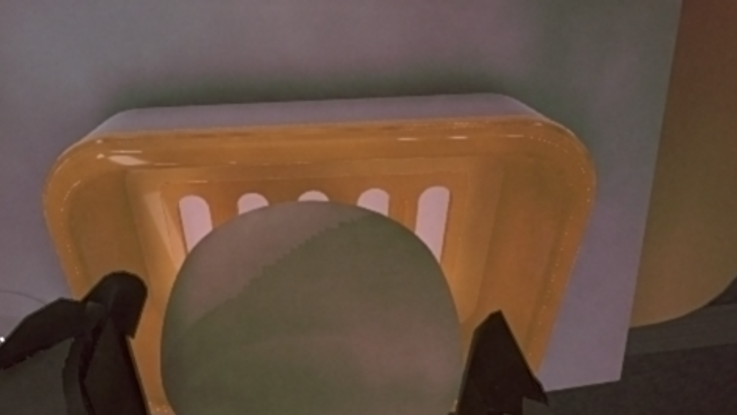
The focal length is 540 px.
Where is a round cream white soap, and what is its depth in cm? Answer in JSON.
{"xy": [335, 282], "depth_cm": 9.5}
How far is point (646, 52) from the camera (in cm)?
13.5
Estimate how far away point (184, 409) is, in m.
0.112
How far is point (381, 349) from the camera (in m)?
0.096
